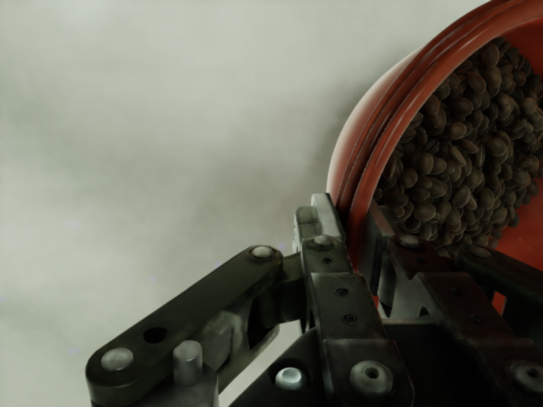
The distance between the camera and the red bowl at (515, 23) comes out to 140 millimeters.
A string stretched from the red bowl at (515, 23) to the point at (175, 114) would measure 135 millimeters.
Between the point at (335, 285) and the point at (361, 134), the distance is 66 millimeters.
